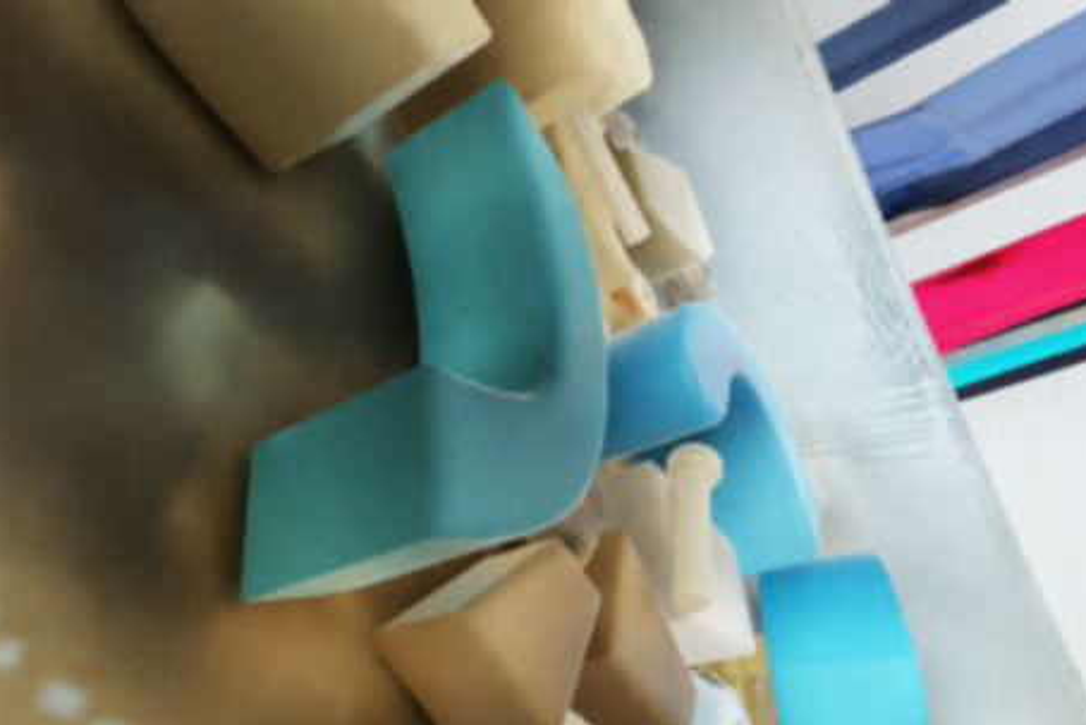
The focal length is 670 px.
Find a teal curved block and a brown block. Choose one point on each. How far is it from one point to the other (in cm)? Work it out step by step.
Teal curved block: at (525, 293), depth ≈ 5.1 cm
Brown block: at (534, 596), depth ≈ 4.4 cm
Difference across the image ≈ 2.1 cm
Depth difference = 5.1 - 4.4 = 0.7 cm
Distance = √(difference across the image² + depth difference²) = √(2.1² + 0.7²) = 2.2 cm
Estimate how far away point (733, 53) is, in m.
0.121
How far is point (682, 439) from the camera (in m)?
0.083
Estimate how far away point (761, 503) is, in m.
0.081
